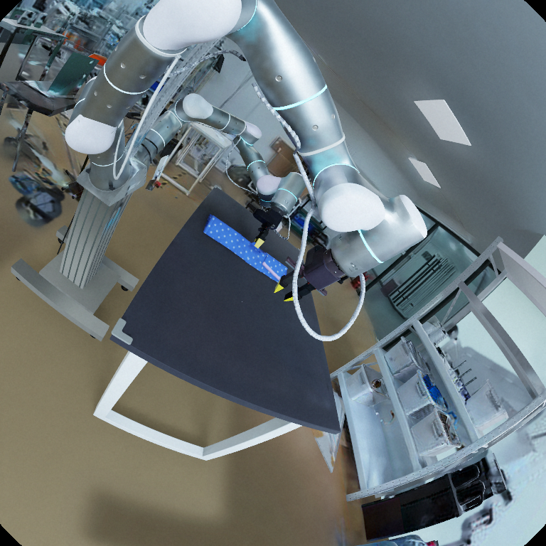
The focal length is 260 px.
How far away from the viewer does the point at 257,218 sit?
3.444 feet

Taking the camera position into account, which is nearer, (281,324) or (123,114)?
(123,114)

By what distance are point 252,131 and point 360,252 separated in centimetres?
104.9

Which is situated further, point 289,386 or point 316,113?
point 289,386

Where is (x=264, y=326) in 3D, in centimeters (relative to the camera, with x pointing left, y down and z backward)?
(2.8, 16.8, -79.0)

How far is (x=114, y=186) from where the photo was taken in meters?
0.727

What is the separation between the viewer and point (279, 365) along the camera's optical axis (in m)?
0.706

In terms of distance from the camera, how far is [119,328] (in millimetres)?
427

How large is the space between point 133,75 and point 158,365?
0.524 m

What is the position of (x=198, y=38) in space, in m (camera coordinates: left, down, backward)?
(0.088, -0.279, -0.204)

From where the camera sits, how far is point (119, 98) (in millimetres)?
302

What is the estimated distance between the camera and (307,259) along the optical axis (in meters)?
0.596

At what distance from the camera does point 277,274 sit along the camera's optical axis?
1.077m

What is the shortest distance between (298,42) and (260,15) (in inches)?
2.66

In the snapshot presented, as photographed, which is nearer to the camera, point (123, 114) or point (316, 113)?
point (316, 113)

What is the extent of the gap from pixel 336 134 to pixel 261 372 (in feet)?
1.878

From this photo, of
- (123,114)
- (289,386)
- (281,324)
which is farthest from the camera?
(281,324)

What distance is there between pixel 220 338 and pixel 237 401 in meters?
0.166

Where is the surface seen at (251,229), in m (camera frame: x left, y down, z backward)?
(0.111, -0.219, -1.288)

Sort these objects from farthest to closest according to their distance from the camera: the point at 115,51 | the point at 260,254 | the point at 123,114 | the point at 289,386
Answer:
1. the point at 260,254
2. the point at 289,386
3. the point at 123,114
4. the point at 115,51

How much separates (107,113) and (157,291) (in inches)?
16.23

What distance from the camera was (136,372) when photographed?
0.568 meters

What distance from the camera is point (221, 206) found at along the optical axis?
122.7cm
